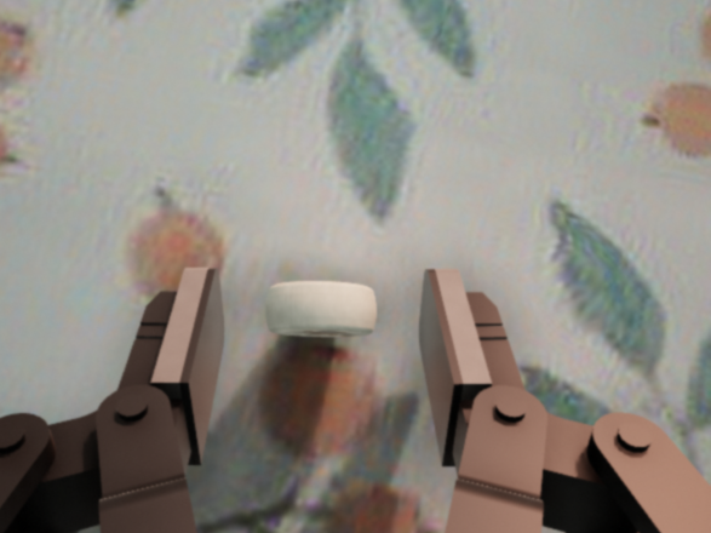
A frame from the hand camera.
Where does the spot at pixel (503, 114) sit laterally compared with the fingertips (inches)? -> 1.8 in right.
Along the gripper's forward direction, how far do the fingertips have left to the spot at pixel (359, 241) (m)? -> 0.023 m.
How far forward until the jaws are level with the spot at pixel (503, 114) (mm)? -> 45 mm.
